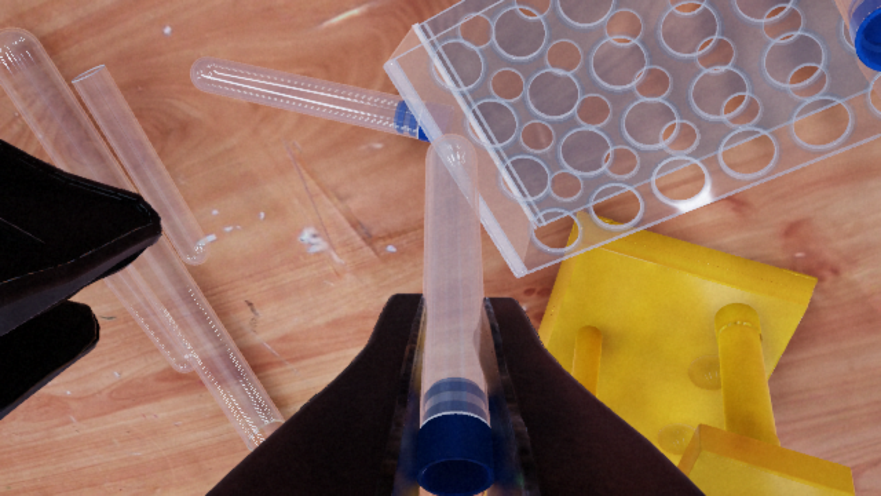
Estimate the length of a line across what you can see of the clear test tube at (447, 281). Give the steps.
True size: about 1.1 cm
Edge pixels: (422, 281), (483, 281)
Size in pixels = 483 - 422 = 61 px
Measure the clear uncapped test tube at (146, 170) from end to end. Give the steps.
True size: about 7.6 cm
Edge pixels: (86, 70), (201, 262)
Size in pixels = sqrt((201 - 86)^2 + (262 - 70)^2) = 224 px
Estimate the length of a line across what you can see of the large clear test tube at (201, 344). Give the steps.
True size: about 1.7 cm
Edge pixels: (186, 355), (225, 329)
Size in pixels = sqrt((225 - 186)^2 + (355 - 329)^2) = 47 px
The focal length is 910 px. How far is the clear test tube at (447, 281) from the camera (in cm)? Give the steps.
Depth = focal length * true size / size in pixels = 910 * 1.1 / 61 = 16.4 cm
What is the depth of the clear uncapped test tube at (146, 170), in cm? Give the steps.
Depth = focal length * true size / size in pixels = 910 * 7.6 / 224 = 30.9 cm
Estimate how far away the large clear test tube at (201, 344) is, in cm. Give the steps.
Depth = focal length * true size / size in pixels = 910 * 1.7 / 47 = 32.9 cm
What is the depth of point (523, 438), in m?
0.118
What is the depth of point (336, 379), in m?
0.133
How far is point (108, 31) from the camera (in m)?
0.297
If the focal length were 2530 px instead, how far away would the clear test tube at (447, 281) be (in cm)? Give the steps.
Depth = focal length * true size / size in pixels = 2530 * 1.1 / 61 = 45.6 cm
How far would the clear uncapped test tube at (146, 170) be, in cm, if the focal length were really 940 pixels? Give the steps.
Depth = focal length * true size / size in pixels = 940 * 7.6 / 224 = 31.9 cm
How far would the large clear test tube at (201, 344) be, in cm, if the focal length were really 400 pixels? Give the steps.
Depth = focal length * true size / size in pixels = 400 * 1.7 / 47 = 14.5 cm
